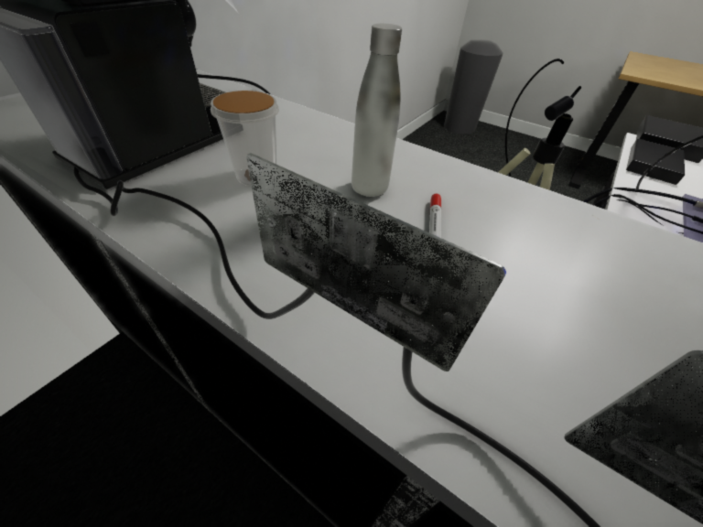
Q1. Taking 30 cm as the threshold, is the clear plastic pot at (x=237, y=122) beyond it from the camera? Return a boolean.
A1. True

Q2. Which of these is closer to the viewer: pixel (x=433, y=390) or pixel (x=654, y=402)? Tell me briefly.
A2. Pixel (x=654, y=402) is closest.

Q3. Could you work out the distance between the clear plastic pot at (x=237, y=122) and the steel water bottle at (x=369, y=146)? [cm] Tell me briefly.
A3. Roughly 20.3 cm in a straight line.

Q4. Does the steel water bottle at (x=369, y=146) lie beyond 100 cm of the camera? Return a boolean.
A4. False

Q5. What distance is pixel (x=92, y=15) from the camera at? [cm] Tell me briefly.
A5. About 45.4 cm from the camera.

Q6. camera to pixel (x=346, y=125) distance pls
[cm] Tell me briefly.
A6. Approximately 80.5 cm.

